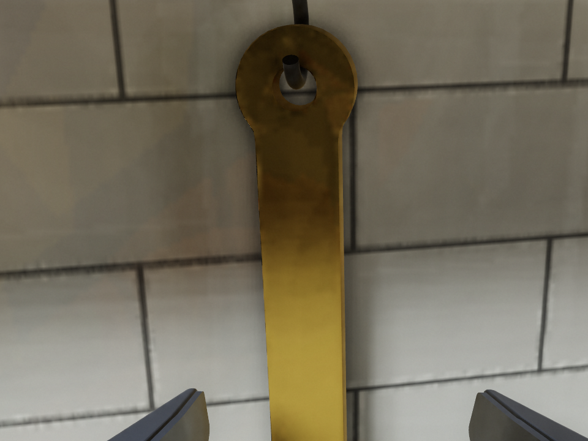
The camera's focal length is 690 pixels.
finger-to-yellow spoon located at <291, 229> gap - 3.5 cm
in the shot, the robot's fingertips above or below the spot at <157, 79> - below
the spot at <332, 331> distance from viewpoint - 13.8 cm
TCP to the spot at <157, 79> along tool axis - 6.0 cm
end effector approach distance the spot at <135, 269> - 4.2 cm
